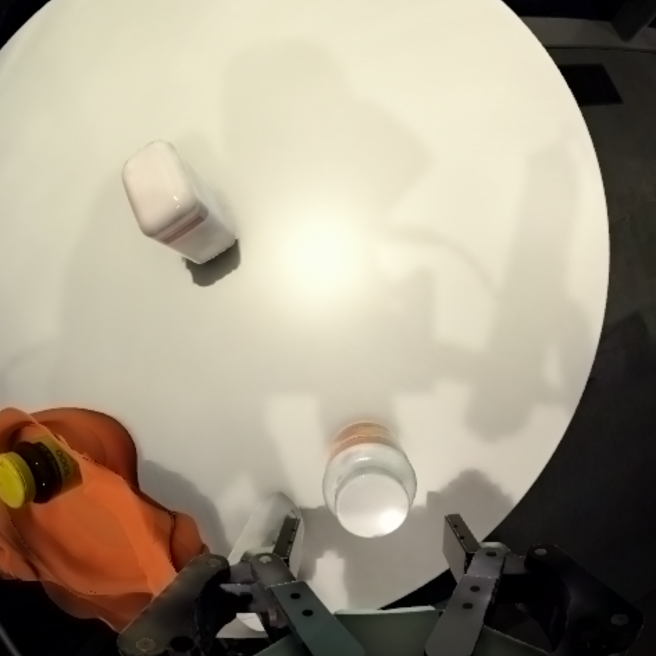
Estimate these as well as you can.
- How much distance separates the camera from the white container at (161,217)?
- Its depth is about 0.200 metres.
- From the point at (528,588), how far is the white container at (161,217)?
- They're about 0.250 metres apart.
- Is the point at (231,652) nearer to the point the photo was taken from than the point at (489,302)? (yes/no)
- no
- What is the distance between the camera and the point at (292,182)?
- 0.292 metres, roughly.
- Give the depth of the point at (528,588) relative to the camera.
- I'd say 0.103 metres.
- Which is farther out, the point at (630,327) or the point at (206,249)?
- I'd go with the point at (630,327).
